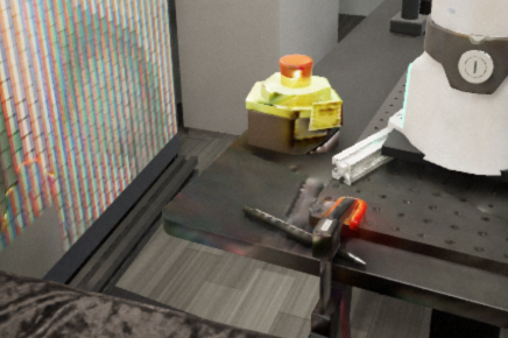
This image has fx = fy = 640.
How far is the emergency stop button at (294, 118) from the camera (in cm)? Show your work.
True size ≈ 12.2 cm
Edges: (294, 54), (294, 156)
Size in pixels = 156 - 54 = 102 px
Depth = focal length * true size / size in pixels = 640 * 12.2 / 102 = 76.5 cm
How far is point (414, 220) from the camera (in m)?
0.621
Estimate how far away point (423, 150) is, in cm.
67.1
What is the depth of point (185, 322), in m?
0.547
